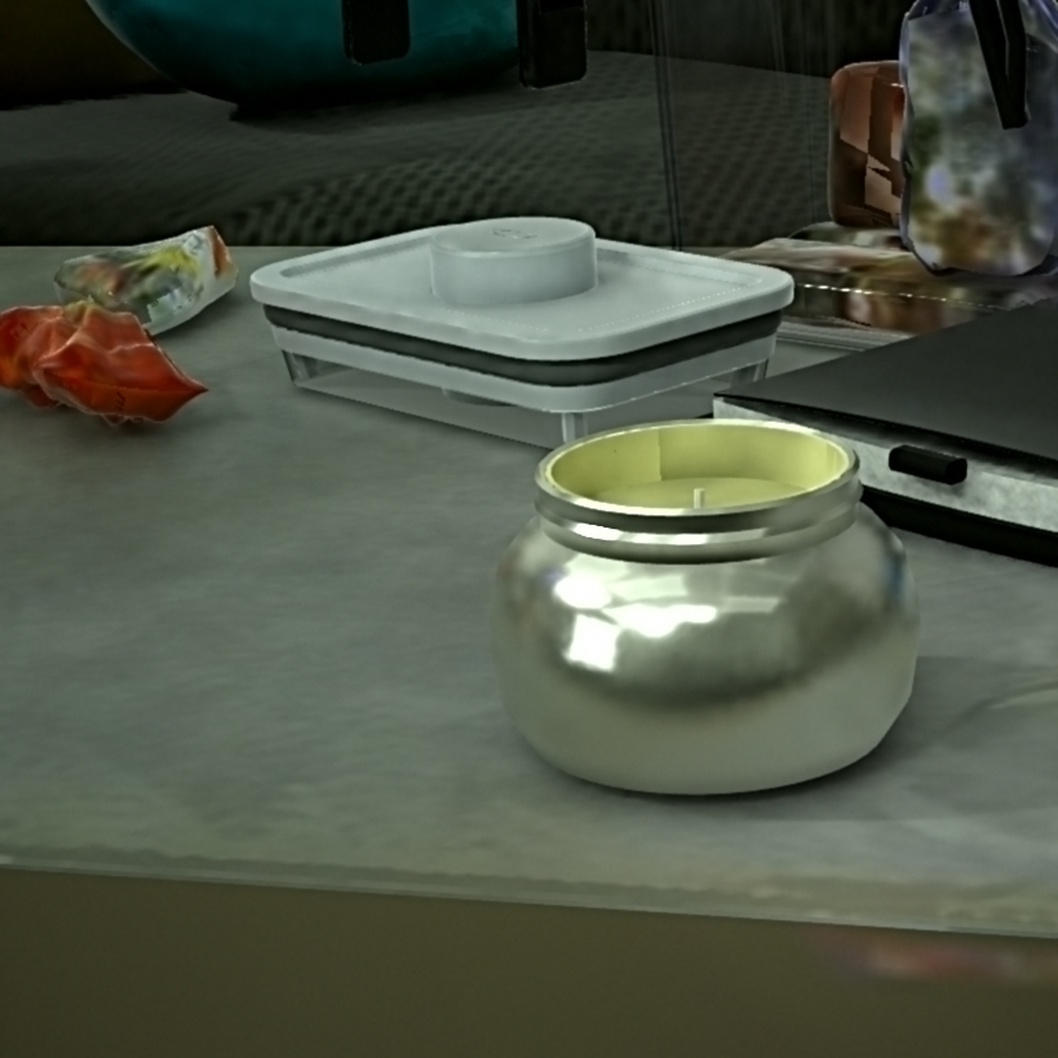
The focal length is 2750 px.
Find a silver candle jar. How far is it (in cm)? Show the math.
Location: (741, 626)
Endpoints: (489, 606), (918, 606)
Size in pixels = 918 − 489 = 429 px
Actual size ≈ 8.4 cm
Distance from the camera = focal length × actual size / size in pixels = 2750 × 8.4 / 429 = 53.8 cm
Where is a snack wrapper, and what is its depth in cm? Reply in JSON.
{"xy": [127, 281], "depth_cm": 92.8}
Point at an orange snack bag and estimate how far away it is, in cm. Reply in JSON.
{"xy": [47, 368], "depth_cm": 78.2}
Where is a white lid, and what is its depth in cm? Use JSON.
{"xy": [507, 339], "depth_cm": 75.6}
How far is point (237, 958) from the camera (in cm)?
52.2
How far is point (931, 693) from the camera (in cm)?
58.4
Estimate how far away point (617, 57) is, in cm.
159.6
